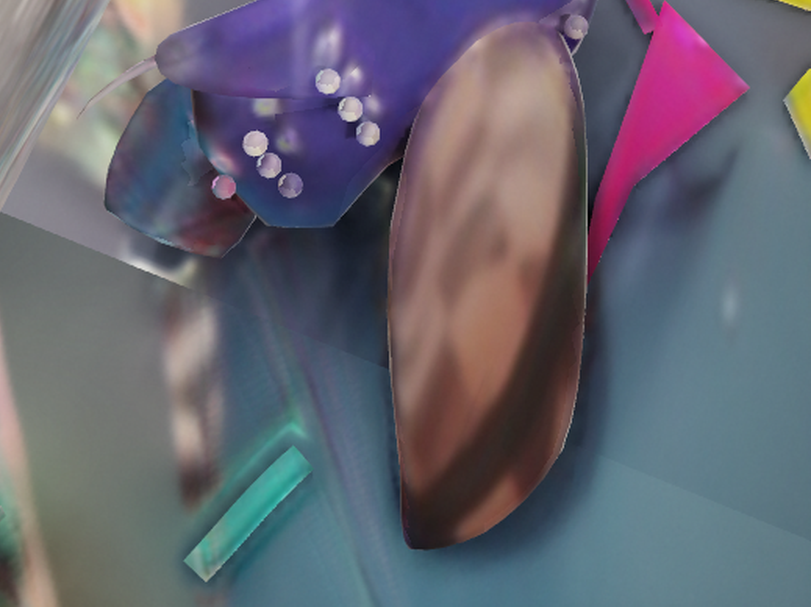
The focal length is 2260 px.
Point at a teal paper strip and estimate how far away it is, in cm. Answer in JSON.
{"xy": [222, 543], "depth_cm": 81.6}
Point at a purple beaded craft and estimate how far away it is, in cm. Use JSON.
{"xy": [257, 81], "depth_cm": 78.1}
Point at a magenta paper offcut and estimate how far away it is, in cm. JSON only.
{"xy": [700, 80], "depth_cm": 85.3}
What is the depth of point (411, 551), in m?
0.812
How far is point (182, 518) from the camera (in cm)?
82.2
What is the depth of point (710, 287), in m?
0.831
